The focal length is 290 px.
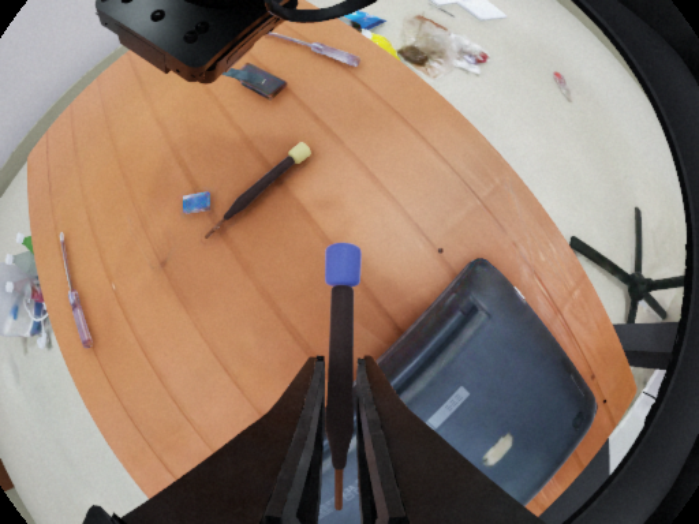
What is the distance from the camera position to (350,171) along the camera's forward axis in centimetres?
21.2

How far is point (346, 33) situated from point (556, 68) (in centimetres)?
124.2

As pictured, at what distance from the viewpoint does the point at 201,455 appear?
0.170 m

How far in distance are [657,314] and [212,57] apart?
1.425 m

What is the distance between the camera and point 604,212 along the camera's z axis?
70.3cm

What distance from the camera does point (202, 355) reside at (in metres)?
0.185

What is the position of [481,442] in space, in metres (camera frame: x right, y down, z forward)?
(0.091, 0.125, 0.155)

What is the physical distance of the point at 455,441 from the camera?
0.510 ft

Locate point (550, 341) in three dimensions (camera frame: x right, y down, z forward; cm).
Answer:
(15.2, 6.0, 17.3)

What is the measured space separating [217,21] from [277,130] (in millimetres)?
145

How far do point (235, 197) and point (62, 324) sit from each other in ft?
0.774

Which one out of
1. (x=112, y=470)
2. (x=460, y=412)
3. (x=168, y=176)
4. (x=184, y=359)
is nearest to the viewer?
(x=460, y=412)

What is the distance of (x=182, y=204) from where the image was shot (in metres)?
0.204

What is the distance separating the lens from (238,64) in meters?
0.232

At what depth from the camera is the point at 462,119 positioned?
0.225 meters

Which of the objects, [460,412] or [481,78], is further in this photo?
[481,78]

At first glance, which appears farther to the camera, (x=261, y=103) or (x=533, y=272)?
(x=261, y=103)

